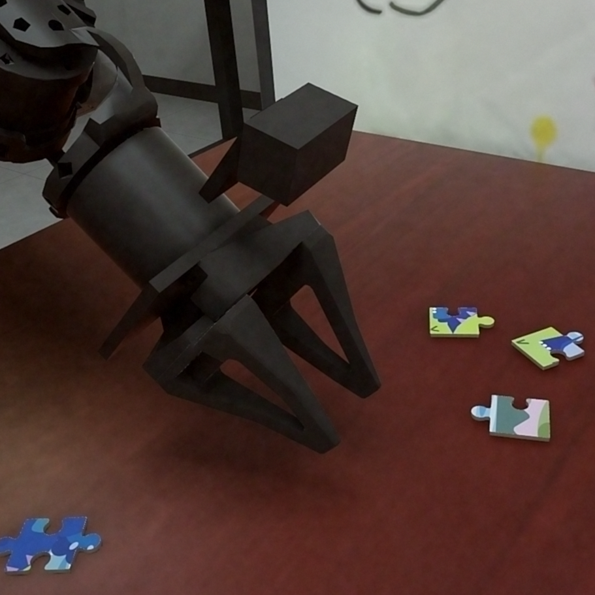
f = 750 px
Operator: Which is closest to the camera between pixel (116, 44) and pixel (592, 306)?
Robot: pixel (116, 44)
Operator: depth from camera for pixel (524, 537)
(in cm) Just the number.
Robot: 32.7
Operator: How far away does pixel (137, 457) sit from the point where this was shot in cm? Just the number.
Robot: 38.9
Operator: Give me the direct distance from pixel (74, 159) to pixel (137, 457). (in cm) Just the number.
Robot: 16.2
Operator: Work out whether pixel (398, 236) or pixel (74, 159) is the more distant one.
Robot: pixel (398, 236)
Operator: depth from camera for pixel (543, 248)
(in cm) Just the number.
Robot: 54.4
